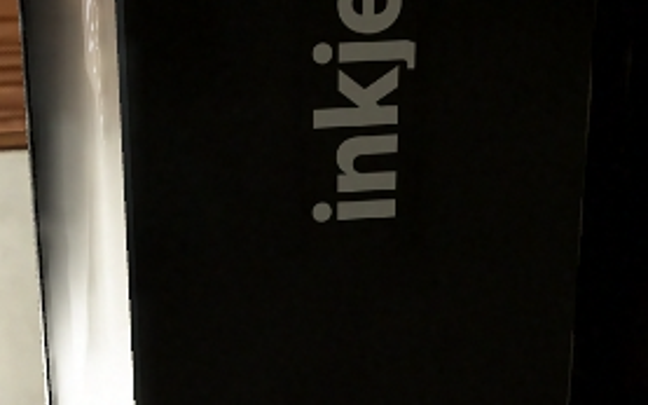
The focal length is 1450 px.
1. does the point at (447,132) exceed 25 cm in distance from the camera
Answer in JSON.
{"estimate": false}
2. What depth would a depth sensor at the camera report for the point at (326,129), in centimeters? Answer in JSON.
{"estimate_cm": 17.1}
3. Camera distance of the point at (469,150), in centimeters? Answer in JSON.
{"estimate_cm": 17.5}
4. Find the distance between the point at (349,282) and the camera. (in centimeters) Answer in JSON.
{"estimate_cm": 17.9}
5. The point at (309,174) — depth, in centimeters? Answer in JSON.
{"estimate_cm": 17.3}
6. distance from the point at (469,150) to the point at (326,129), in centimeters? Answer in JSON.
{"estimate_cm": 1.8}
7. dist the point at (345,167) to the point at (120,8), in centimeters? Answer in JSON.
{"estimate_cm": 3.3}
